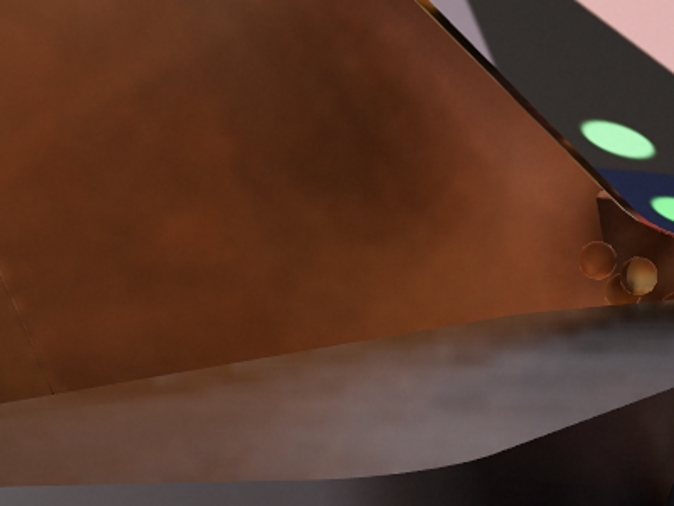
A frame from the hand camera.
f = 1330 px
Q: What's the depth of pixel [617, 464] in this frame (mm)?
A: From the lens, pixel [617, 464] is about 65 millimetres away.
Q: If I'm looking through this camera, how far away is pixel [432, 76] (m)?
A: Relative to the camera, pixel [432, 76] sits at a depth of 0.227 metres.
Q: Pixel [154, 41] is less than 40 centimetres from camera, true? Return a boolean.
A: true
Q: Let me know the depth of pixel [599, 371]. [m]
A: The distance between the lens and pixel [599, 371] is 0.089 metres.
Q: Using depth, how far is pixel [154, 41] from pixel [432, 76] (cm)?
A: The 3D distance between pixel [154, 41] and pixel [432, 76] comes to 6.9 centimetres.
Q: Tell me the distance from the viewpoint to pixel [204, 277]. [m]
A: Pixel [204, 277] appears at a camera distance of 0.185 metres.
